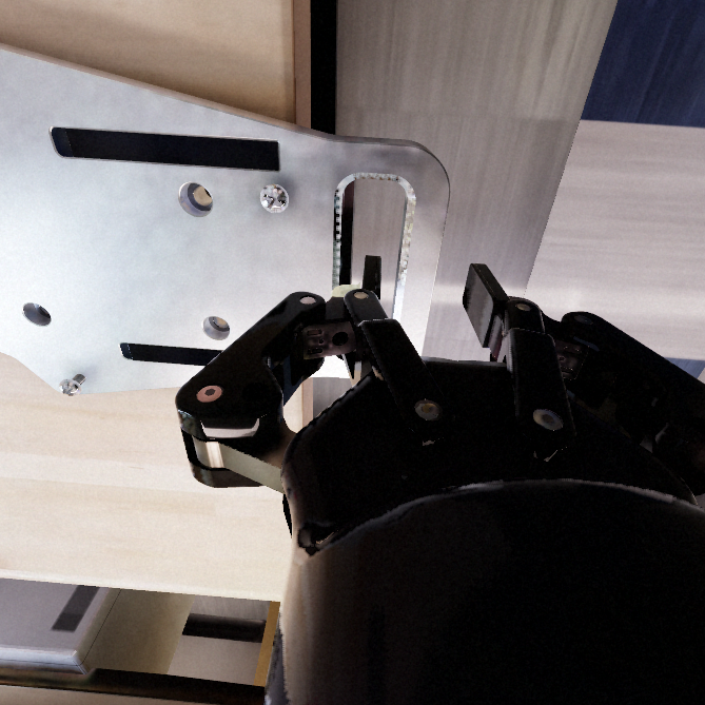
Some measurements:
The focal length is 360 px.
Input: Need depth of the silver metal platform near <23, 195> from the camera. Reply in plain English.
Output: Approximately 0.155 meters.
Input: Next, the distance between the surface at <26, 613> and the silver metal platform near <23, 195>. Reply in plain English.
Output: About 1.097 meters apart.
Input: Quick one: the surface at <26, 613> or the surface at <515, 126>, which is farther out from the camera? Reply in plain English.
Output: The surface at <26, 613> is more distant.
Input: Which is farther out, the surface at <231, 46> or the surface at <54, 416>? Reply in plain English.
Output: Farther: the surface at <54, 416>
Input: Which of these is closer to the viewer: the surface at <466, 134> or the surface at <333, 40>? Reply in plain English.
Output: The surface at <333, 40>.
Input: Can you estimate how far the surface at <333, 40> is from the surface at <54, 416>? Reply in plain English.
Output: ~0.777 meters
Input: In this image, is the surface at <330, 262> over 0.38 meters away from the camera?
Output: No.
